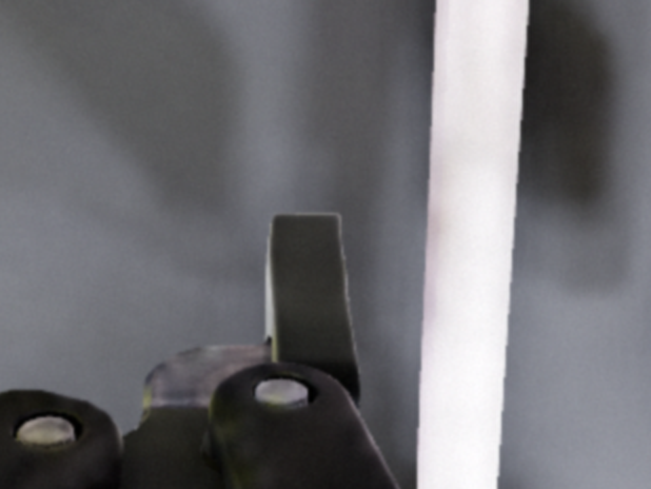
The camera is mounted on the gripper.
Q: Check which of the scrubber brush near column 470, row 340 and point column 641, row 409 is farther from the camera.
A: point column 641, row 409
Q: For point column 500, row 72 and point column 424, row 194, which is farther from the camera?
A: point column 424, row 194
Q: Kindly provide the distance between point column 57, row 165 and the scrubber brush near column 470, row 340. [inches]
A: 2.1
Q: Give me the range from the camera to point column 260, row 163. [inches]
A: 7.0
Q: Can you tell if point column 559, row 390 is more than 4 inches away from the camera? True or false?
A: True
